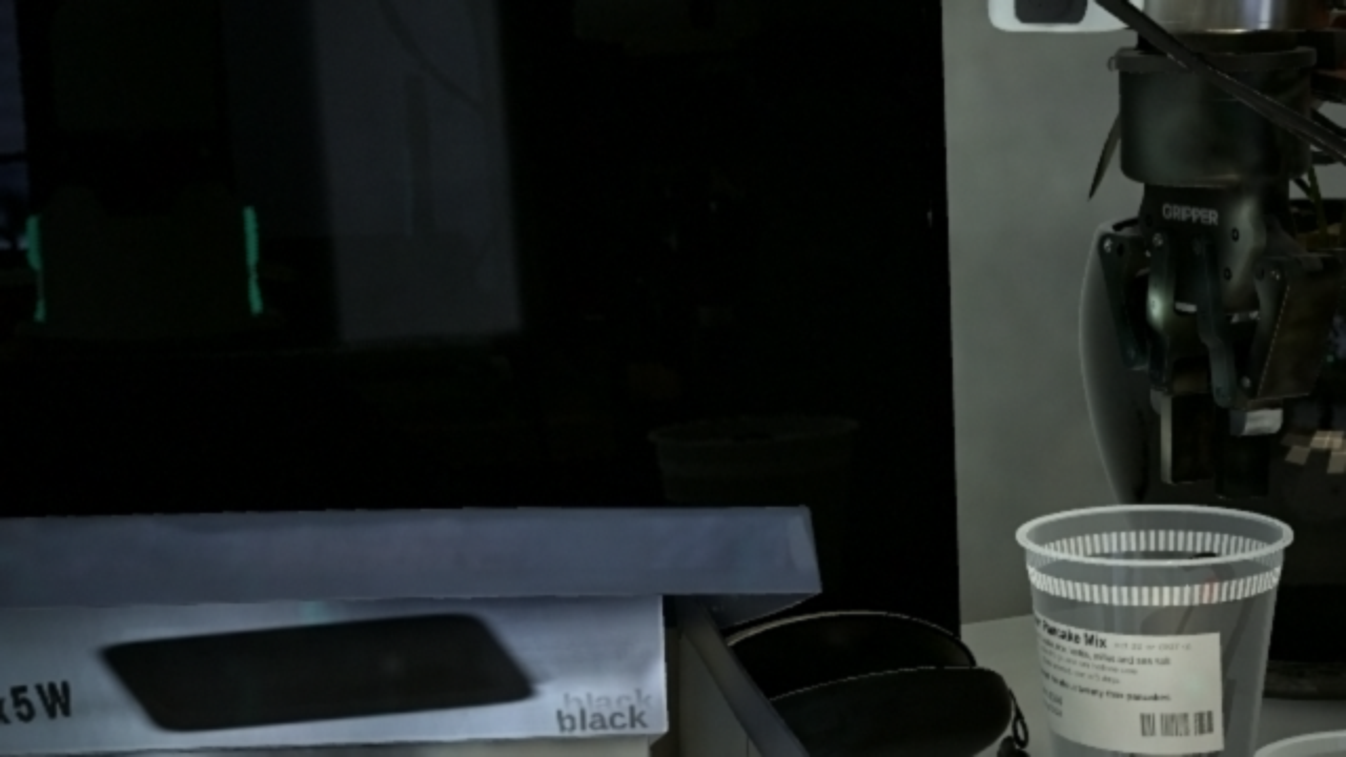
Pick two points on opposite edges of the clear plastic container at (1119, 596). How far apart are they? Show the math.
Actual size ~ 9.6 cm
Edges: (1037, 630), (1269, 630)
Apparent size = 1269 - 1037 = 232 px
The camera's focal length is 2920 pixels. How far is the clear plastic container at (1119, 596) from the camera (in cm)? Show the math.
Depth = focal length * actual size / apparent size = 2920 * 9.6 / 232 = 120.8 cm
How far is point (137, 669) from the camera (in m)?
1.012
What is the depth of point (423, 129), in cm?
129.3
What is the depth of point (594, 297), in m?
1.334
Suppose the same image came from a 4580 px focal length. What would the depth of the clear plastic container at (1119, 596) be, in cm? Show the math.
Depth = focal length * actual size / apparent size = 4580 * 9.6 / 232 = 189.5 cm
